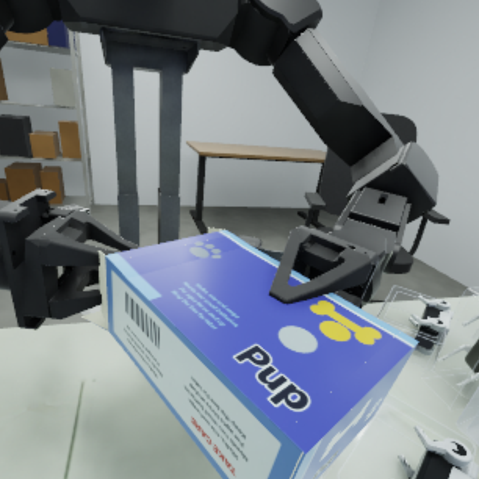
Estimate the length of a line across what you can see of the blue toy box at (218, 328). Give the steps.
Actual size ≈ 18.1 cm
Endpoints: (131, 250), (348, 444)
Size in pixels = √((348 - 131)² + (444 - 250)²) = 291 px
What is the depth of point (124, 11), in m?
0.47
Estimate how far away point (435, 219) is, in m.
1.53
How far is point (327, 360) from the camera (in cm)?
16.8
